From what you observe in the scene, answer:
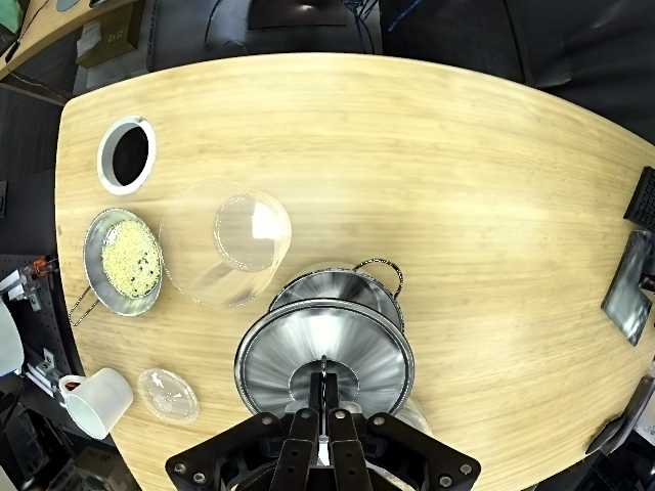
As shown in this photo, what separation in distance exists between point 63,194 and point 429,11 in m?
1.404

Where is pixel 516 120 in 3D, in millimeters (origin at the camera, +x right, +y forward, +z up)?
(222, 261, 147)

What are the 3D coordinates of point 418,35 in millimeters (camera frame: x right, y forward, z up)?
(377, 917, 875)

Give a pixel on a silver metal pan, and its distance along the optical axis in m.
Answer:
(91, 261), 0.255 m

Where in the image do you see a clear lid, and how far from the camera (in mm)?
(184, 404), 293 mm

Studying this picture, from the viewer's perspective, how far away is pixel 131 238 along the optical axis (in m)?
0.265

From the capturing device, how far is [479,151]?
266 millimetres

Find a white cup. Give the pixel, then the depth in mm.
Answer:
(107, 385), 260 mm

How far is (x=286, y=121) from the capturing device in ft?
0.848

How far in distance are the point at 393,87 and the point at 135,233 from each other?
31.6 cm

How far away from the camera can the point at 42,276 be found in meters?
0.333

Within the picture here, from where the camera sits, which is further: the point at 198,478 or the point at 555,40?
the point at 555,40

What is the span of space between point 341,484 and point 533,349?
365 millimetres

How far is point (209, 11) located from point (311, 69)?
3.577 feet

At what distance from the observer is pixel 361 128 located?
0.261m

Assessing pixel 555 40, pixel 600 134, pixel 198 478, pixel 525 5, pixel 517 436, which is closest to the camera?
pixel 198 478

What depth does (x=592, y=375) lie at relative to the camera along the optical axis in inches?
12.58

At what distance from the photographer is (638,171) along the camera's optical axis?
27.1 centimetres

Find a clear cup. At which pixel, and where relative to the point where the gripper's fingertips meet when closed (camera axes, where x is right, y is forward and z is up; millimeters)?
[245,246], offset (-77, 100, 87)

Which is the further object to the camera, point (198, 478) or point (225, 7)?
point (225, 7)

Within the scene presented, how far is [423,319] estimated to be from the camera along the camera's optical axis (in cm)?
28.9

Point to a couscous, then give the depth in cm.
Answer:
(146,269), 27.0 cm
